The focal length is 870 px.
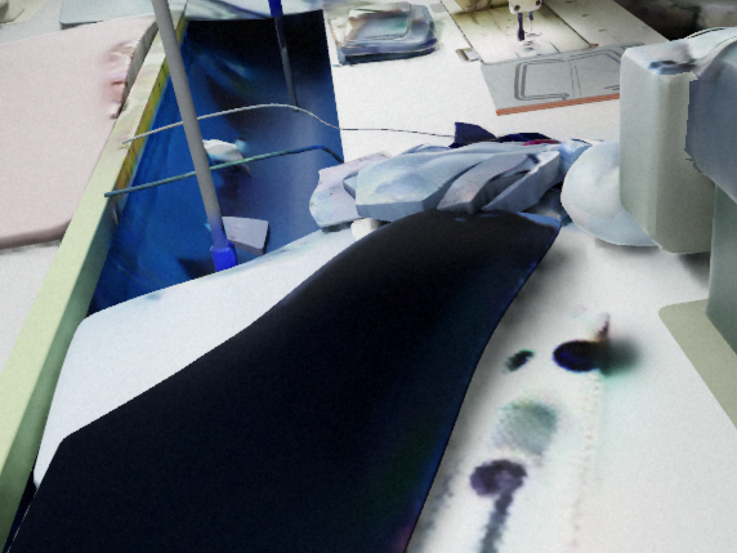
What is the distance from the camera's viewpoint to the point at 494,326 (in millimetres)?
702

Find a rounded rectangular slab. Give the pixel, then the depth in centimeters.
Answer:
(421, 40), 150.0 centimeters

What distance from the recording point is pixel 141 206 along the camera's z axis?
1345 mm

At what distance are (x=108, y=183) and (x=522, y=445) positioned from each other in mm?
741

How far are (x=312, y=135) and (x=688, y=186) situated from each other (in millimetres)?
1240

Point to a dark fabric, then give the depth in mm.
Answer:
(278, 467), 623 mm

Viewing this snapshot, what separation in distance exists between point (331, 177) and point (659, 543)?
2.191ft

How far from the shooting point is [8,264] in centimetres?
110.5

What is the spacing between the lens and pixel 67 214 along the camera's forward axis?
1137 millimetres

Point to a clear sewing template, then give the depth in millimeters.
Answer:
(526, 84), 1295 millimeters

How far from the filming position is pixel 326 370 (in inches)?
26.81

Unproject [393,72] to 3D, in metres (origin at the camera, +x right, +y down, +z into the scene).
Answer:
(0.042, -0.339, 1.446)

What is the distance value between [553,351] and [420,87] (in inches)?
28.30

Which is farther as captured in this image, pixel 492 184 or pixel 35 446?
pixel 492 184

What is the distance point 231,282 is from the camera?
0.905 metres

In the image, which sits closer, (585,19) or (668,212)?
(668,212)

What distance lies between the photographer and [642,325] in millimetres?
765

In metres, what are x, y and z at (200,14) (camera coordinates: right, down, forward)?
(-0.394, -0.613, 2.024)

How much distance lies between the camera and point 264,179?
66.80 inches

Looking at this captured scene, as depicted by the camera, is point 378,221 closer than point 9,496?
No
